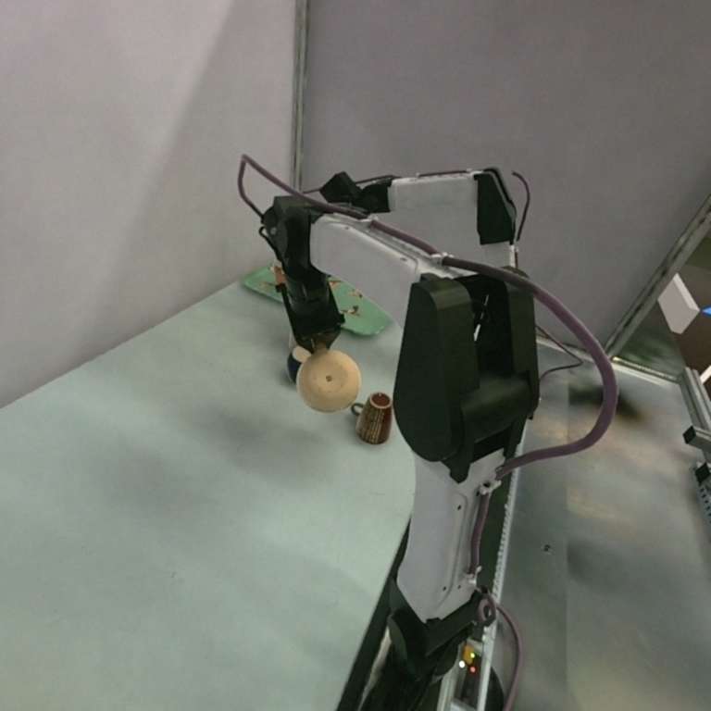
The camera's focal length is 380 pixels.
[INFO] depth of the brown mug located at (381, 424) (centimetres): 68.4
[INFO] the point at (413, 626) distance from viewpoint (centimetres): 37.8
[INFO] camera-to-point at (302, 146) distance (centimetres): 114.5
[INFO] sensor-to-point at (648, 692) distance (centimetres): 47.1
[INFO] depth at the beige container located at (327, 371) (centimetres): 57.5
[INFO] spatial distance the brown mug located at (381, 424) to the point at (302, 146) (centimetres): 91.4
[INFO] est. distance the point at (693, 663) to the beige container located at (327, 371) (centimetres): 63.3
